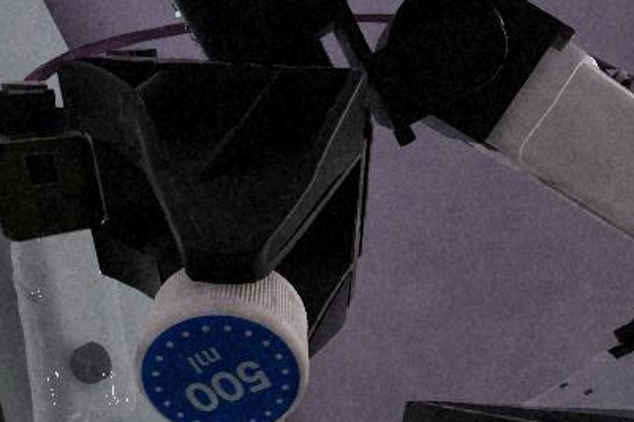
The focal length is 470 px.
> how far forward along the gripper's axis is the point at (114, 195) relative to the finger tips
The point at (114, 195) is 10.9 cm ahead.
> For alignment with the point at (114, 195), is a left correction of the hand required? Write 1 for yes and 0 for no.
1
